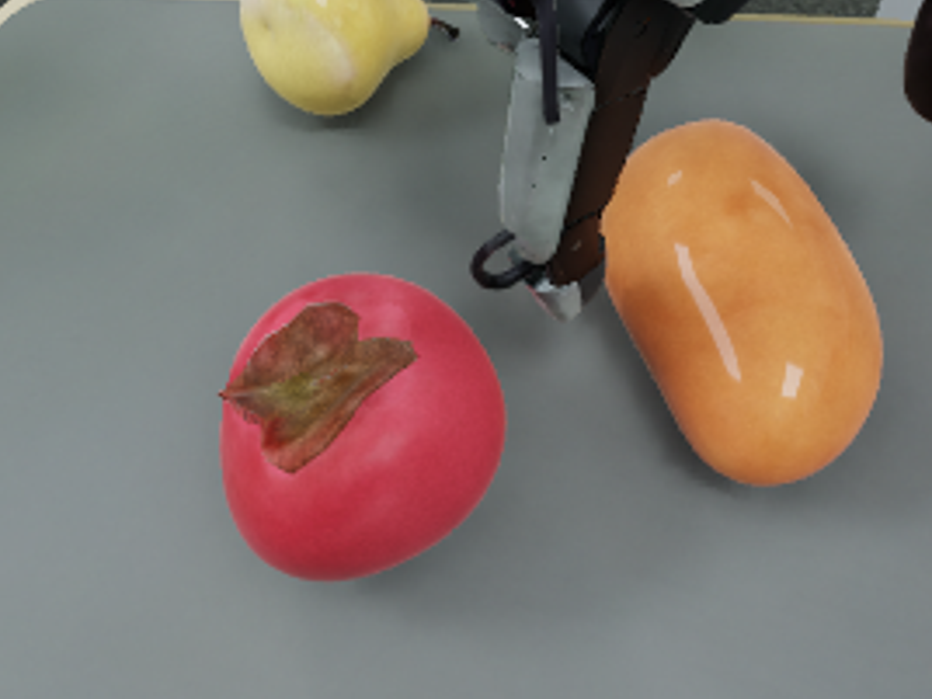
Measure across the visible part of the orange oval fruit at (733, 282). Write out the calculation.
Physical span ~ 10.7 cm
Edges: (654, 135), (831, 462)
Span in pixels = sqrt((831 - 654)**2 + (462 - 135)**2) = 372 px
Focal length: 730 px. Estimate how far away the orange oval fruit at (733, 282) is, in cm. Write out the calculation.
Distance from the camera = focal length * physical span / span in pixels = 730 * 10.7 / 372 = 21.0 cm
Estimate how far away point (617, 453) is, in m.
0.221
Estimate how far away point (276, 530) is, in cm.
16.7
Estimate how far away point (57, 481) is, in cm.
25.1
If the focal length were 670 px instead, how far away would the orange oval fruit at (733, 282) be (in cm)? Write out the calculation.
Distance from the camera = focal length * physical span / span in pixels = 670 * 10.7 / 372 = 19.3 cm
